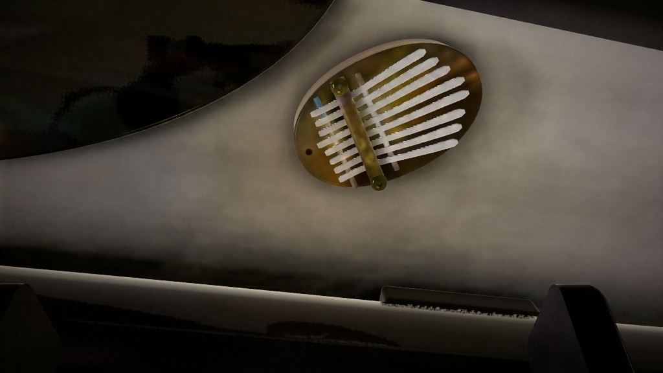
> Ranking the point at (153, 61) and the point at (68, 357) by distance from the camera, which comes out farther?
The point at (153, 61), it's more distant.
> what depth is the point at (156, 48) at
Roughly 20.0 cm from the viewpoint.
> What is the Euclidean distance between the point at (68, 357) and the point at (156, 48)?
The distance is about 10.1 cm.
> So how far is the point at (153, 61) from the point at (515, 244)?
It's about 15.6 cm.
> The point at (140, 153) and the point at (634, 136): distance?
It comes to 18.8 cm.
> The point at (227, 183) is how far from the camera?
It's roughly 22.7 cm from the lens.
> Does the gap between the lens and the point at (634, 136) exceed 10 cm? Return a boolean.
True
> What's the distance from my viewpoint to the point at (140, 153)?
The depth is 22.2 cm.
